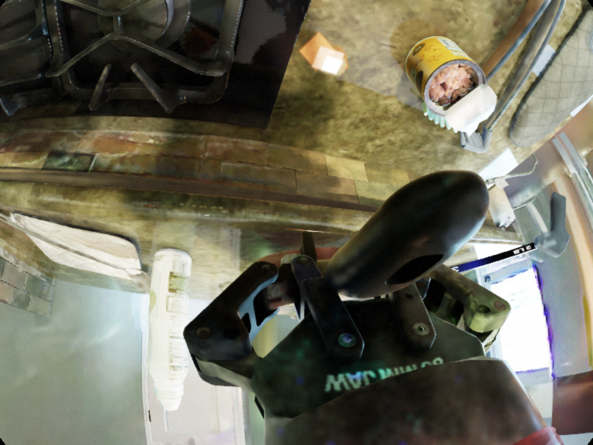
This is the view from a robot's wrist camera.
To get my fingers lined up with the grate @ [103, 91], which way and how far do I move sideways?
About 25.0 centimeters to the left.
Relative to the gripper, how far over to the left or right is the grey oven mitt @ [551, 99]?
About 39.0 centimeters to the right, I think.
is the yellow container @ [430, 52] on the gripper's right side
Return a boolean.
true
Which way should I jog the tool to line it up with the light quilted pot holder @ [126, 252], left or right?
From what I can see, left.
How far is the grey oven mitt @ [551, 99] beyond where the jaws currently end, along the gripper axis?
About 10.8 centimeters, forward only.
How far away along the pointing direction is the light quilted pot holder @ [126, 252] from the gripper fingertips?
About 9.5 centimeters.
